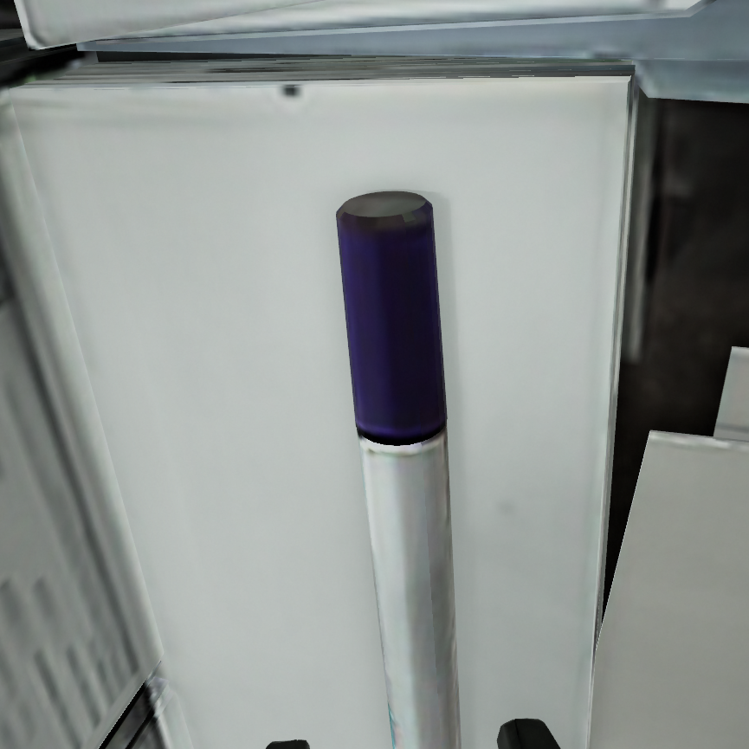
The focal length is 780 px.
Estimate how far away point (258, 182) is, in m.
0.106
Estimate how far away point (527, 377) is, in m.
0.108
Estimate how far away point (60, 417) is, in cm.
12.7
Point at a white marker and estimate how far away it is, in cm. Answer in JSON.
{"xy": [412, 482], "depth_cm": 10.7}
